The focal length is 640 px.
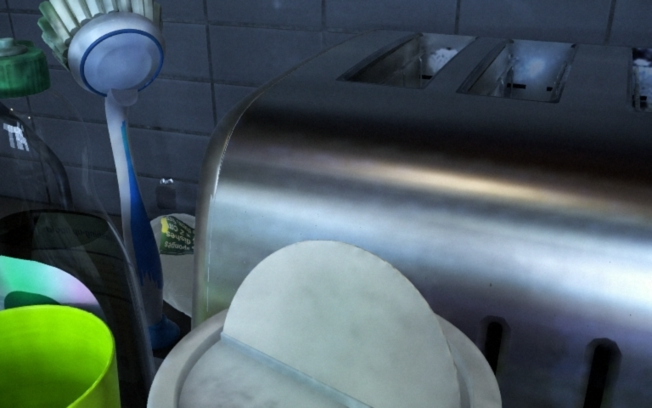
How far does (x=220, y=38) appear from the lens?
20.27 inches

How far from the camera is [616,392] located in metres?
0.207

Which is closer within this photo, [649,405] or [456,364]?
[456,364]

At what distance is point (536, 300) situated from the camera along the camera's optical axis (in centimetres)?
21.2

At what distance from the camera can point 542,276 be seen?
0.211 meters

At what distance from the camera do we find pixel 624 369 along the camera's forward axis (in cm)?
20.5

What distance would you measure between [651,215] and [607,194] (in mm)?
14

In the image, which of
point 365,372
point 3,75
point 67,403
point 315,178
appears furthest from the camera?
point 67,403

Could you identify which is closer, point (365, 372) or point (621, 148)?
point (365, 372)

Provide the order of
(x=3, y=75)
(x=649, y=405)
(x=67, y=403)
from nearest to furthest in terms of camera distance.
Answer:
(x=649, y=405) → (x=3, y=75) → (x=67, y=403)

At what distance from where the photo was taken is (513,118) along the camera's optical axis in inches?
9.53

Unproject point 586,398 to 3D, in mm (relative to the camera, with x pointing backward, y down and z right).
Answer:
(-217, 66, 88)

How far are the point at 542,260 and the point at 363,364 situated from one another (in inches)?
3.84

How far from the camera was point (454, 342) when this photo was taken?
15.5 centimetres

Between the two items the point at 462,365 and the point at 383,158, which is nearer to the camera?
the point at 462,365

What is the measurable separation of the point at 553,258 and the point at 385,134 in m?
0.075

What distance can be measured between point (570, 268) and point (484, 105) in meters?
0.077

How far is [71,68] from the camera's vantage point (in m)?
0.312

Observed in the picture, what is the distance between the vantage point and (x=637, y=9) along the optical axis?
41.0 centimetres

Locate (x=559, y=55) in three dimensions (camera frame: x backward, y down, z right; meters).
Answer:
(-0.369, -0.085, 0.134)

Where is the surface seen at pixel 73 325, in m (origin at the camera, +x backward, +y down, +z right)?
(-0.299, 0.056, -0.118)

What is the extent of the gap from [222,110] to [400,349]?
436 mm

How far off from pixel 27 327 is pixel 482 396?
23.8 cm
